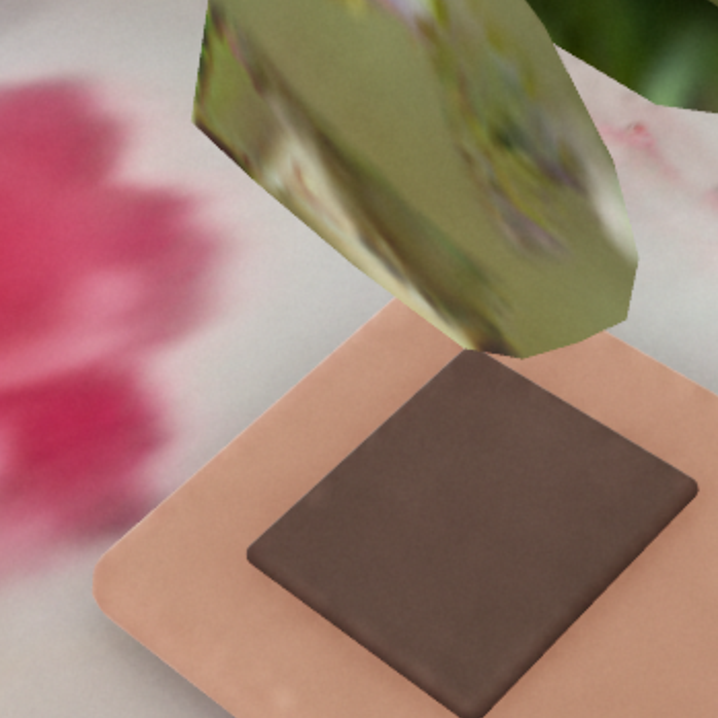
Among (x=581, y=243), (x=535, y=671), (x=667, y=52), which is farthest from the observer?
(x=535, y=671)

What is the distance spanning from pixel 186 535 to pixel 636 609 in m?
0.059

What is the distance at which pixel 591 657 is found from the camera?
23.3cm

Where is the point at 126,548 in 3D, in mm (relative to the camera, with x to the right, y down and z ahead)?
(-30, 25, 250)

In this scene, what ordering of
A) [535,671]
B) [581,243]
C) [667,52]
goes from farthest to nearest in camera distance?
[535,671] > [667,52] > [581,243]

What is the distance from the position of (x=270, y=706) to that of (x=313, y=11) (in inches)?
5.19

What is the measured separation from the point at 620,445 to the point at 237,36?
129mm

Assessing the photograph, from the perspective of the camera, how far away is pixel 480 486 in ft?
0.817

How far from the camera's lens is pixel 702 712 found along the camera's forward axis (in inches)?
8.90

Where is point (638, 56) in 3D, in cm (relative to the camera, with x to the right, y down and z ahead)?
(1.8, -2.0, 12.6)

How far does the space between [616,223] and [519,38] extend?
1.1 centimetres

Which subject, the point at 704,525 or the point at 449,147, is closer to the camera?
the point at 449,147

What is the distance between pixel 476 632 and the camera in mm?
235

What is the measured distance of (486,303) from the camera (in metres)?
0.122

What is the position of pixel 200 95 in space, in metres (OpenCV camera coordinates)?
(-0.012, -0.020, 0.146)

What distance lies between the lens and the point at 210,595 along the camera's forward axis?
0.244m

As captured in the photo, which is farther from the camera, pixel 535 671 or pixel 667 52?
pixel 535 671

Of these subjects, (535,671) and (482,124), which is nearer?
(482,124)

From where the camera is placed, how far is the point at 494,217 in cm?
11.1

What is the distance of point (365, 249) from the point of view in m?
0.132

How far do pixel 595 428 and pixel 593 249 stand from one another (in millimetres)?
153

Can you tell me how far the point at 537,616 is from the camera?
9.26 inches
